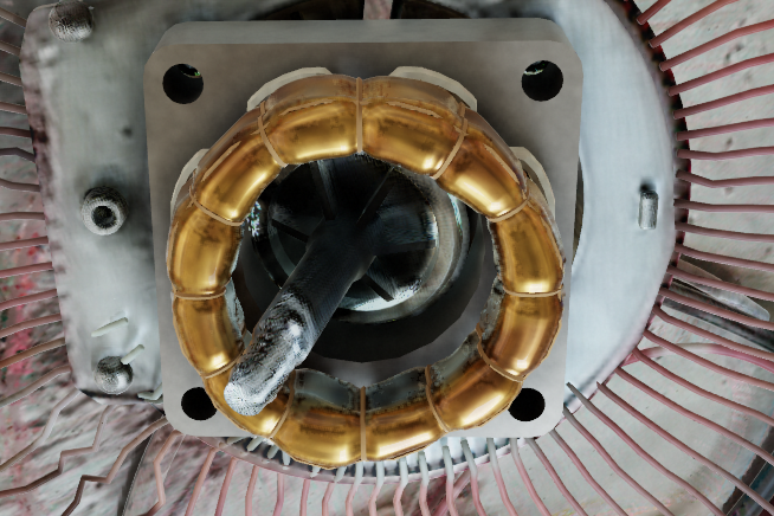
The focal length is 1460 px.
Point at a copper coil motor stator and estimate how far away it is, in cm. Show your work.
Pixel: (500, 354)
Edge pixels: (362, 20), (367, 461)
Size in pixels = sqrt((367 - 362)^2 + (461 - 20)^2) = 441 px
Actual size: about 6.2 cm
Depth = focal length * actual size / size in pixels = 1460 * 6.2 / 441 = 20.5 cm
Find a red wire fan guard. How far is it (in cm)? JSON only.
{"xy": [638, 243], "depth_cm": 23.1}
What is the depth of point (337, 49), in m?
0.201
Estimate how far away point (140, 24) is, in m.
0.220
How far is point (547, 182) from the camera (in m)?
0.204
